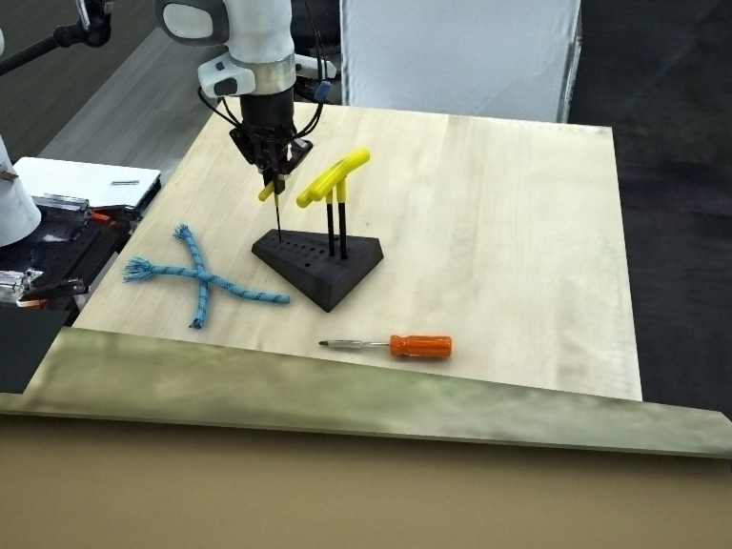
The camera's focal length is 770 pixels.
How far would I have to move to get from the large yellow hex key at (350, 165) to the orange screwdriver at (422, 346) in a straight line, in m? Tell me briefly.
Straight line: 0.27 m.
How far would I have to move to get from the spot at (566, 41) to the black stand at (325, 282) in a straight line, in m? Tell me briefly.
Straight line: 1.84 m.
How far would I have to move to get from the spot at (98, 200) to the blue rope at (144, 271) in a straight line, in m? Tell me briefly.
Straight line: 0.46 m.
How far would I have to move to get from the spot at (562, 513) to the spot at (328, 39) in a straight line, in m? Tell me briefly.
Straight line: 2.57 m.
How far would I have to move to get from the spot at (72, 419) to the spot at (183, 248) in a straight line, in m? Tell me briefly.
Straight line: 0.70 m.
